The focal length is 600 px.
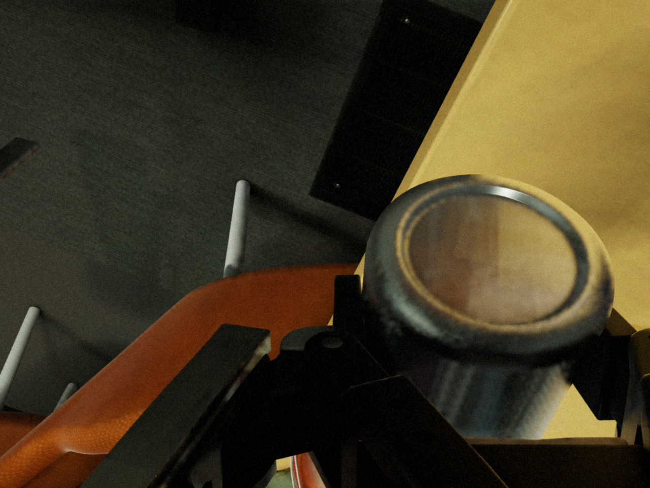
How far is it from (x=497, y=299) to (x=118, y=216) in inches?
53.16

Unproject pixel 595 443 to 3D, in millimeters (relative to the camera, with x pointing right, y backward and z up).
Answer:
(44, -96, -32)

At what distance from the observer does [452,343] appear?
0.113 m

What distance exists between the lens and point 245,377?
10.9cm

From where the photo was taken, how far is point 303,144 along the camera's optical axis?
115.6cm

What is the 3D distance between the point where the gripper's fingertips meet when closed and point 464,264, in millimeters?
47

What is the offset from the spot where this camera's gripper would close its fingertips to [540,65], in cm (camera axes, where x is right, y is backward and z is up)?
(5.1, -7.3, 8.9)

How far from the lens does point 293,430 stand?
120 millimetres

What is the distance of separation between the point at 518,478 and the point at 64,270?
1.593 meters

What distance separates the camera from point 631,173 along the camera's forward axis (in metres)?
0.265

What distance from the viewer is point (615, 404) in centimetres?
13.0

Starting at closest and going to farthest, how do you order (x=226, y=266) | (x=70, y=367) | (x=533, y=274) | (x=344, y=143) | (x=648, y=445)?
(x=648, y=445) < (x=533, y=274) < (x=226, y=266) < (x=344, y=143) < (x=70, y=367)

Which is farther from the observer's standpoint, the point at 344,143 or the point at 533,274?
the point at 344,143

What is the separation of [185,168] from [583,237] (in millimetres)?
1181

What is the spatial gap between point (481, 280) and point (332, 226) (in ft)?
3.760

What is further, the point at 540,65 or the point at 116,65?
the point at 116,65

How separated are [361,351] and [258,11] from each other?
0.992m

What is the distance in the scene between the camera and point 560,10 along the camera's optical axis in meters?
0.229

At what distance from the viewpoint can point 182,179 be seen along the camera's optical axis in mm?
1266

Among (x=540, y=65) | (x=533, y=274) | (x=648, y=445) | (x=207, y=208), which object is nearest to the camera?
(x=648, y=445)

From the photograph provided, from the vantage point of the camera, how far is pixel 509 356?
0.112 meters

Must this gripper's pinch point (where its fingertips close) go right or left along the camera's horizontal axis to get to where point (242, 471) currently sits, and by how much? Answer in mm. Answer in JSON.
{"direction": "left", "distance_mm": 53}

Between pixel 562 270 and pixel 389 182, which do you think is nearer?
pixel 562 270

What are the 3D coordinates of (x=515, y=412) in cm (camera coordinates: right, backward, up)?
(4.0, -12.6, -3.6)

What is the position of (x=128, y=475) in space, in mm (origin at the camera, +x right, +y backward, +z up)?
(-27, -81, -31)

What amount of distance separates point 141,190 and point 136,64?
11.52 inches

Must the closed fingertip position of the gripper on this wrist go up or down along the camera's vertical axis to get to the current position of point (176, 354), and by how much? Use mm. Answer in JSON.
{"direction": "down", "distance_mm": 112}
